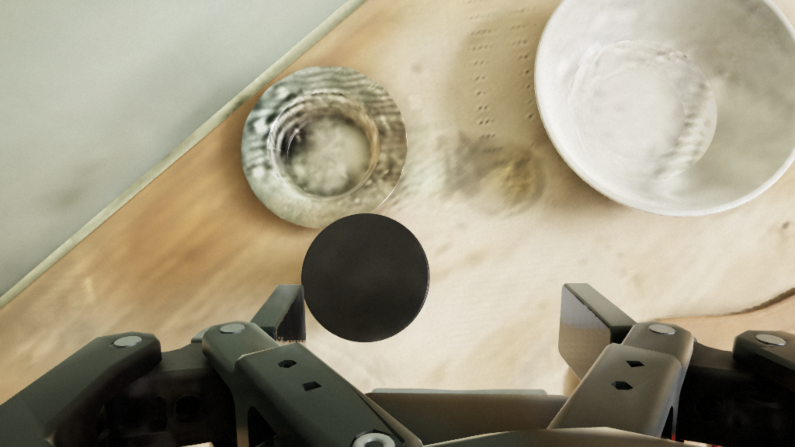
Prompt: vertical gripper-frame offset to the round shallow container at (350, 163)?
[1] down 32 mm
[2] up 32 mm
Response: 2

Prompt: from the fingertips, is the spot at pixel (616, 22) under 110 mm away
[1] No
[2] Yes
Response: 1

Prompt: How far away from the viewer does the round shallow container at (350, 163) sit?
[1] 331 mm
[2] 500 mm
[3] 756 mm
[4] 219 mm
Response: 1

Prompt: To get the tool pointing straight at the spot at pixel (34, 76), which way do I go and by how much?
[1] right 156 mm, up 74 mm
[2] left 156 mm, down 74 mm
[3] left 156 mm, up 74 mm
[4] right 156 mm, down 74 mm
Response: 3

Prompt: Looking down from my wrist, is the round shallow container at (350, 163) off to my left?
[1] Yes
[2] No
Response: 1

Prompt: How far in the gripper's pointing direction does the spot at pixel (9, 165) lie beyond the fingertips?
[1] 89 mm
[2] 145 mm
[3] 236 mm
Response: 1

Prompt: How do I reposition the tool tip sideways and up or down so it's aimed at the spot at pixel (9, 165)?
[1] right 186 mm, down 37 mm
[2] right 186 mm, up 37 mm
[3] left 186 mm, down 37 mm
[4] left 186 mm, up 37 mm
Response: 4

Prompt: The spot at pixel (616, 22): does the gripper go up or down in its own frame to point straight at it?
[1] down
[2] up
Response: 2

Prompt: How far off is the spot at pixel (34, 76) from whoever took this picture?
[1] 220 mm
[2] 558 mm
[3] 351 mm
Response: 1

